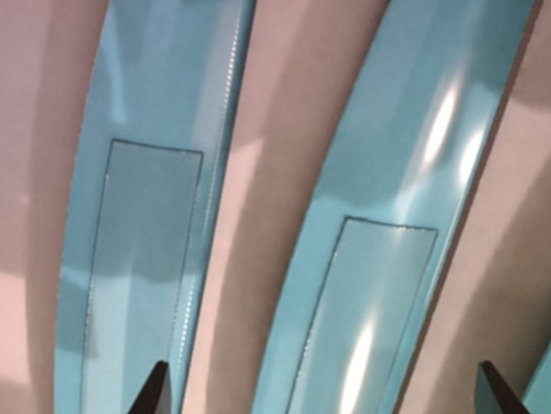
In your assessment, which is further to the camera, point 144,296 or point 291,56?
point 144,296

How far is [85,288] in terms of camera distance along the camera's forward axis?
0.870 feet

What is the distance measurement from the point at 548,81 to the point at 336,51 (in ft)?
0.20

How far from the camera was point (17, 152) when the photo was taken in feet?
0.92

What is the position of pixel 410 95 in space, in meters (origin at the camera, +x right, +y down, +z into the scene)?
(0.037, -0.031, 0.207)

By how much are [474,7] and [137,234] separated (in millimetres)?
130

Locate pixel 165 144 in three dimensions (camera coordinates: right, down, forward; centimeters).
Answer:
(-3.6, -2.0, 24.1)

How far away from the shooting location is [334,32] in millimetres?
223

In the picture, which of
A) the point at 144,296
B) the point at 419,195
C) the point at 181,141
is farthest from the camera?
the point at 144,296

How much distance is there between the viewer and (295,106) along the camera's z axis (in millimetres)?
235

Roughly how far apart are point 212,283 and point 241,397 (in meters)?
0.05

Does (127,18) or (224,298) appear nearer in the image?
(127,18)

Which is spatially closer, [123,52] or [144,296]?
[123,52]

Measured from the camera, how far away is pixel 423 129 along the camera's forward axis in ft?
0.69

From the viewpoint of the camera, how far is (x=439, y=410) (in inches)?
10.08

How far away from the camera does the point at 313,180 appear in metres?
0.24

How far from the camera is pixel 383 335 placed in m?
0.24

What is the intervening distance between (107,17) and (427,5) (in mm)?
96

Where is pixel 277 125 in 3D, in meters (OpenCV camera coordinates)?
(0.001, -0.026, 0.239)

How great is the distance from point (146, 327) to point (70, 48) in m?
0.10

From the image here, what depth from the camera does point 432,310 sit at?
0.826 feet

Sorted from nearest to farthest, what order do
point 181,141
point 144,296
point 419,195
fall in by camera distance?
point 419,195 → point 181,141 → point 144,296

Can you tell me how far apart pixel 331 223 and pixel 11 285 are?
151 millimetres
